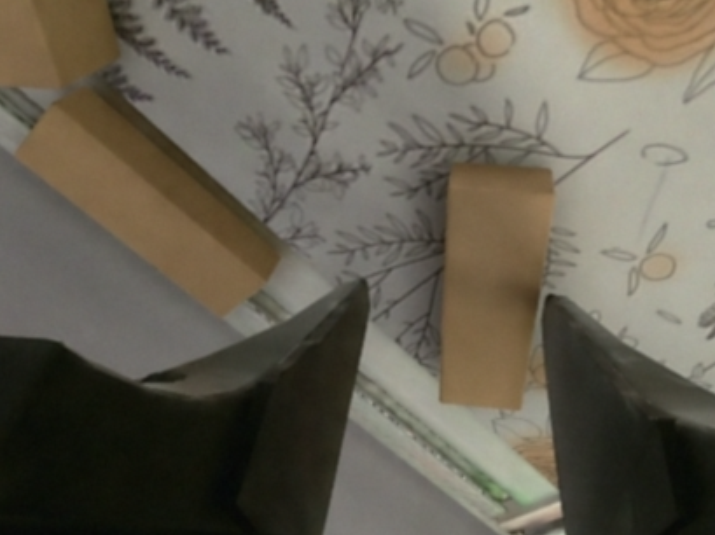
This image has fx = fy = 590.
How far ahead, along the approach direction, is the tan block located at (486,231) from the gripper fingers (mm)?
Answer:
8 millimeters
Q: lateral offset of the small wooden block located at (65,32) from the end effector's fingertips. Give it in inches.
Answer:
3.3 inches to the left
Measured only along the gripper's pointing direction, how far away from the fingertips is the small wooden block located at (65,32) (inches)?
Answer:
0.9 inches
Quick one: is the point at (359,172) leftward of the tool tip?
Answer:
yep
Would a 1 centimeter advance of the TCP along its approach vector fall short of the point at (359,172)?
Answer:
yep
